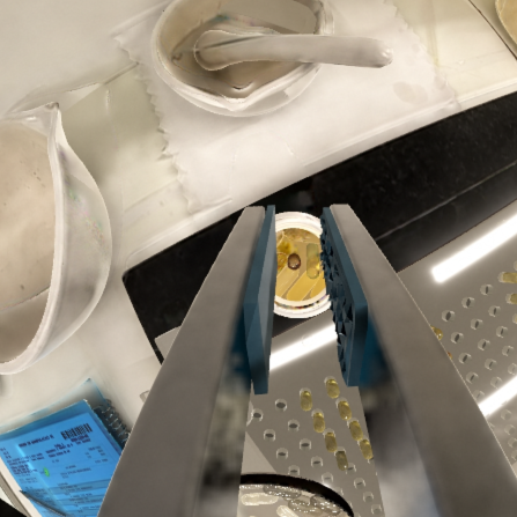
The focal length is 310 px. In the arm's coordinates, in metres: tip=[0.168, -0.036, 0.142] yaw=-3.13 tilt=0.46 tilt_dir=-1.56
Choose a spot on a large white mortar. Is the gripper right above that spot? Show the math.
Large white mortar: at (19, 215)
Spot straight below the gripper: (296, 246)
Offset right in the picture ~ -0.238 m
Offset up in the picture ~ 0.035 m
Picture right, in the arm's axes = (cos(yaw), sin(yaw)) = (cos(-3.13), sin(-3.13)) = (-1.000, -0.012)
Picture up, in the arm's axes = (-sin(yaw), cos(yaw)) = (0.012, -1.000)
Move = offset right * picture right + offset up * picture up = -0.238 * (-1.000, -0.012) + 0.035 * (0.012, -1.000) = (0.238, -0.032) m
Target = tip + move = (0.168, -0.036) + (0.238, -0.032) = (0.406, -0.068) m
Length of the move = sqrt(0.238**2 + (-0.032)**2) = 0.240 m
Lined up (within 0.02 m)? 0.240 >= 0.02, so no
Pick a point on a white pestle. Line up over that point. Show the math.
White pestle: at (211, 47)
Spot straight below the gripper: (296, 246)
Offset right in the picture ~ -0.057 m
Offset up in the picture ~ 0.143 m
Picture right, in the arm's axes = (cos(yaw), sin(yaw)) = (cos(-3.13), sin(-3.13)) = (-1.000, -0.012)
Picture up, in the arm's axes = (-sin(yaw), cos(yaw)) = (0.012, -1.000)
Move = offset right * picture right + offset up * picture up = -0.057 * (-1.000, -0.012) + 0.143 * (0.012, -1.000) = (0.059, -0.142) m
Target = tip + move = (0.168, -0.036) + (0.059, -0.142) = (0.227, -0.178) m
Length of the move = sqrt(0.059**2 + (-0.142)**2) = 0.154 m
Lined up before moving (within 0.02 m)? 0.154 >= 0.02, so no
